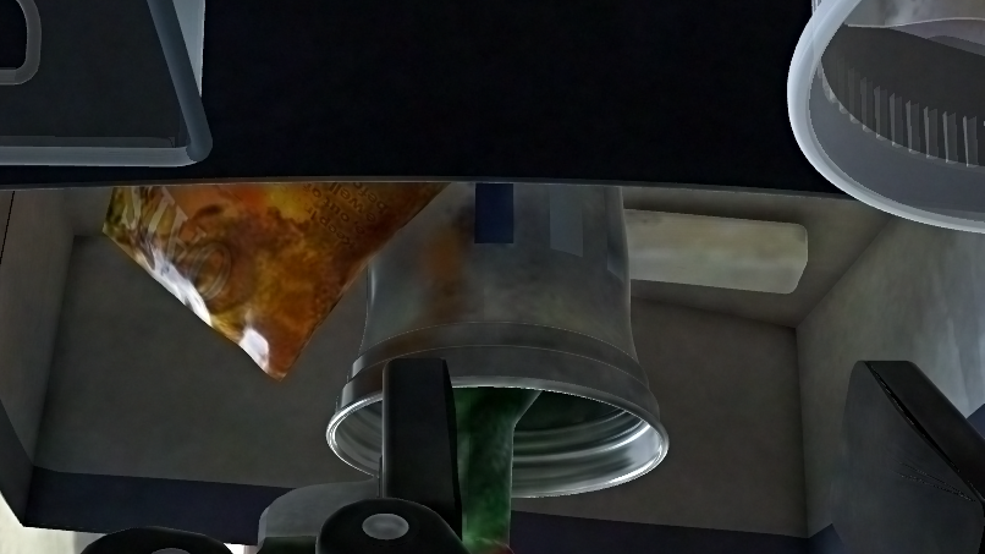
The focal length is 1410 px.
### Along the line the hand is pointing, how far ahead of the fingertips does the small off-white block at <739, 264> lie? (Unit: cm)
33.0 cm more.

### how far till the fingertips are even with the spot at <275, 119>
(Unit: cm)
Roughly 12.5 cm.

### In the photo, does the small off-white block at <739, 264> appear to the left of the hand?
no

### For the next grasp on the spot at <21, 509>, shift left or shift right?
Hmm, left.

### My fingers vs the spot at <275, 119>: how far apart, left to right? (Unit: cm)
Approximately 4.9 cm to the left.

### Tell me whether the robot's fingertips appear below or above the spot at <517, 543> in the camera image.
The robot's fingertips appear above the spot at <517, 543> in the camera image.

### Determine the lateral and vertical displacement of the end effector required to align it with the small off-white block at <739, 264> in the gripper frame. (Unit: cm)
Move the gripper 10.6 cm to the right and 9.9 cm down.

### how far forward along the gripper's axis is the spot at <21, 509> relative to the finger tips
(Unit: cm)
Approximately 30.1 cm.

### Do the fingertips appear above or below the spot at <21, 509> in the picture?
The fingertips appear above the spot at <21, 509> in the picture.

